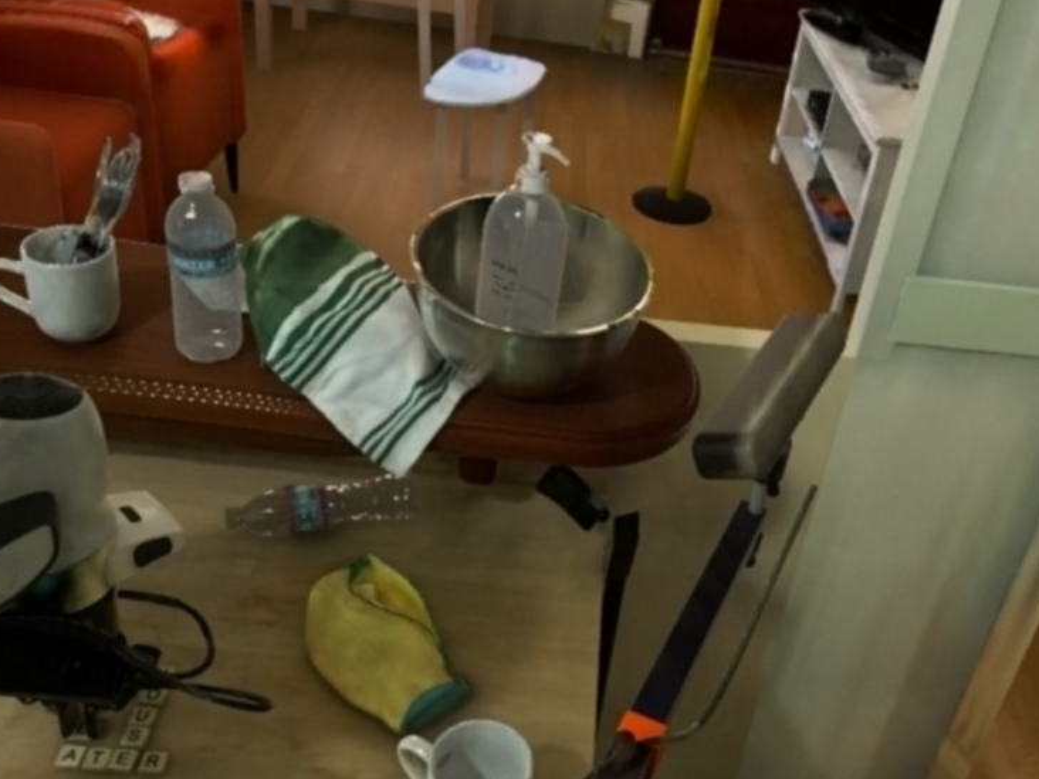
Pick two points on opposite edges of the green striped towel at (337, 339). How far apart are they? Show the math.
Physical span ≈ 16.8 cm
Edges: (295, 390), (394, 274)
Span in pixels = √((394 - 295)² + (390 - 274)²) = 153 px
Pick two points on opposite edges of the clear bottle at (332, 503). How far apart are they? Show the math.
Physical span ≈ 19.4 cm
Edges: (225, 517), (418, 492)
Span in pixels = √((418 - 225)² + (517 - 492)²) = 195 px
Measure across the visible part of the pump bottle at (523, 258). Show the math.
Physical span ≈ 8.5 cm
Edges: (481, 253), (564, 263)
Span in pixels = √((564 - 481)² + (263 - 253)²) = 84 px
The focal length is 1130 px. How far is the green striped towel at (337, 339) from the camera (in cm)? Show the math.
Depth = focal length · physical span / span in pixels = 1130 · 16.8 / 153 = 124.1 cm
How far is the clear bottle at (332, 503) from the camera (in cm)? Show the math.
Depth = focal length · physical span / span in pixels = 1130 · 19.4 / 195 = 112.4 cm
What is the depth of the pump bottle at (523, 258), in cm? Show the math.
Depth = focal length · physical span / span in pixels = 1130 · 8.5 / 84 = 114.3 cm
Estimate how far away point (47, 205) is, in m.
2.30
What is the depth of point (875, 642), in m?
1.77
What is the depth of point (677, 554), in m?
1.64
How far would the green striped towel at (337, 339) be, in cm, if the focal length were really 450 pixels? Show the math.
Depth = focal length · physical span / span in pixels = 450 · 16.8 / 153 = 49.4 cm
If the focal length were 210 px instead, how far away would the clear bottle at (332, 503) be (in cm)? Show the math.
Depth = focal length · physical span / span in pixels = 210 · 19.4 / 195 = 20.9 cm
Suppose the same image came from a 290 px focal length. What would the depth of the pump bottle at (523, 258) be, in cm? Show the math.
Depth = focal length · physical span / span in pixels = 290 · 8.5 / 84 = 29.3 cm
